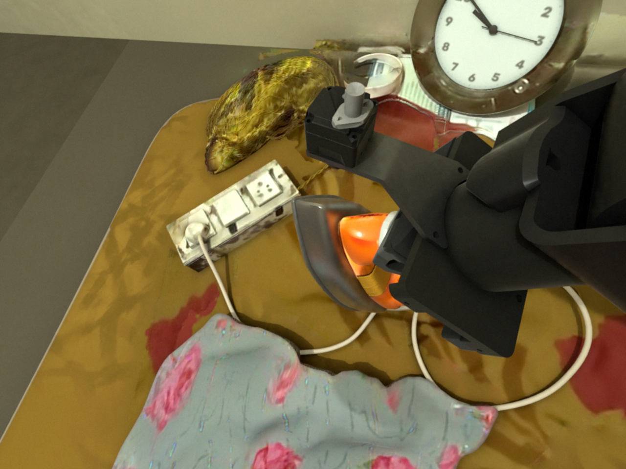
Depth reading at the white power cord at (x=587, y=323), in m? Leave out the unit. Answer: 0.382
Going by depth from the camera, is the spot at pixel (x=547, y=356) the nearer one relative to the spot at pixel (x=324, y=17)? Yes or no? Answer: yes
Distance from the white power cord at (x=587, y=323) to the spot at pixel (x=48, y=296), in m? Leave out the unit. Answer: 0.830
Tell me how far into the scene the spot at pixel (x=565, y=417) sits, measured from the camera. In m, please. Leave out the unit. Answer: 0.390
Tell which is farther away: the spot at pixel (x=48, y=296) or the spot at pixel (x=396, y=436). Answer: spot at pixel (x=48, y=296)
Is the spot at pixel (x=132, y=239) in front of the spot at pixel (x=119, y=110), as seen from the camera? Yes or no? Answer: yes
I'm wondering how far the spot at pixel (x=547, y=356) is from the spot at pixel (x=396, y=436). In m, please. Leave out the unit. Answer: 0.228
